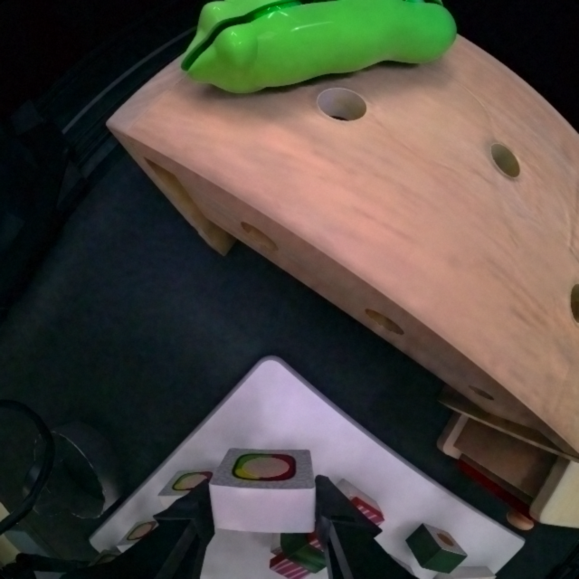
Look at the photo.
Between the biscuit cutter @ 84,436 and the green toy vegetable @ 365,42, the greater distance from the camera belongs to the biscuit cutter.
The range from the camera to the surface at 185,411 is 16.9 cm.
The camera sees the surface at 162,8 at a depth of 22.2 cm.
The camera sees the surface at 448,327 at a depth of 5.1 cm.
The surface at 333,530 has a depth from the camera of 6.3 cm.
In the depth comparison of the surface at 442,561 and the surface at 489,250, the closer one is the surface at 489,250.
